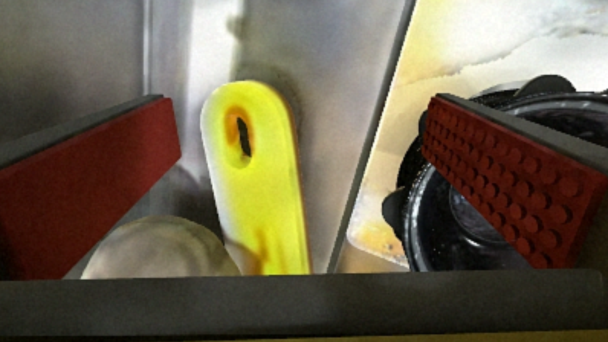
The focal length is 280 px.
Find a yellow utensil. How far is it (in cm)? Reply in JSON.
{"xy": [251, 203], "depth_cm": 9.5}
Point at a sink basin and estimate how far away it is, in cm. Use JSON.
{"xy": [355, 258], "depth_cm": 29.6}
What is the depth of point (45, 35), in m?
0.07
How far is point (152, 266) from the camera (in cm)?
8.1
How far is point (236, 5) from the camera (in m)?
0.09
